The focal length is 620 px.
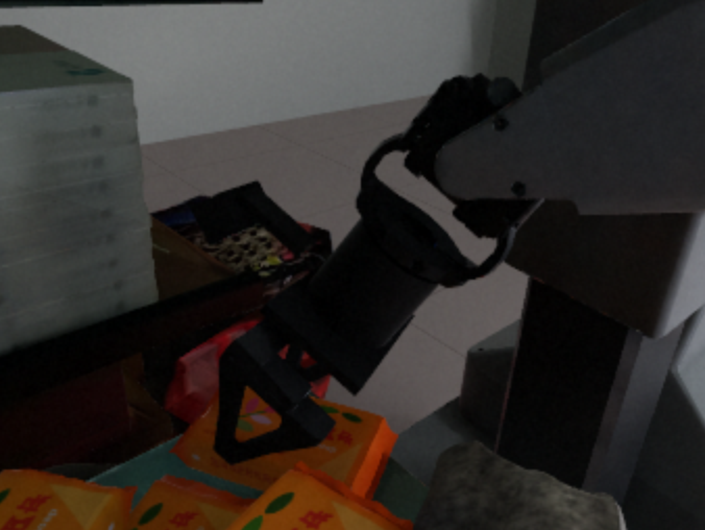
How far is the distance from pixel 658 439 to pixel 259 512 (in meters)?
0.604

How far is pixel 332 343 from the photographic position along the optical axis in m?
0.331

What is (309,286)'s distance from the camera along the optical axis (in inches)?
13.93

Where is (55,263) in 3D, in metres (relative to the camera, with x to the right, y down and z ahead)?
(-0.218, -0.002, 0.488)

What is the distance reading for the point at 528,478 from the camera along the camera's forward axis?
248 millimetres

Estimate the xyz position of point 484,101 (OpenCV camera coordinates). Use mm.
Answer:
(63, -78, 287)

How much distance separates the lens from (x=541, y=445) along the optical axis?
63.3 cm

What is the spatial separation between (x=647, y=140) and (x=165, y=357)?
1049 millimetres

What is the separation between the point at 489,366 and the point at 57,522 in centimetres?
66.7

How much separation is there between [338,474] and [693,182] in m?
0.249

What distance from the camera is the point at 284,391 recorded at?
0.318 metres

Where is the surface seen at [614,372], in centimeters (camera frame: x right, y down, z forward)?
(23.4, 9.6, 53.5)

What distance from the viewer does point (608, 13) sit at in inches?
16.86

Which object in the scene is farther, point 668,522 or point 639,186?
point 668,522

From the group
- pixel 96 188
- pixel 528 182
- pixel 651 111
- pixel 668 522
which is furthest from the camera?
pixel 668 522

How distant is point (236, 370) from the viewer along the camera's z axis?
1.055ft

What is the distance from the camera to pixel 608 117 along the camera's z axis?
9.52 inches

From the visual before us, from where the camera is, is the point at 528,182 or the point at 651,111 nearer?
the point at 651,111

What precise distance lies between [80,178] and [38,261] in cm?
6.8

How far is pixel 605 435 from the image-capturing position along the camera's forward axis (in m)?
0.570

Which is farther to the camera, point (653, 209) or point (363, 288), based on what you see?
point (363, 288)

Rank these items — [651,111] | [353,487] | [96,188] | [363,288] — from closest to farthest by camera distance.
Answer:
[651,111], [363,288], [353,487], [96,188]

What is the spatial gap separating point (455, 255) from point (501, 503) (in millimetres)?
139
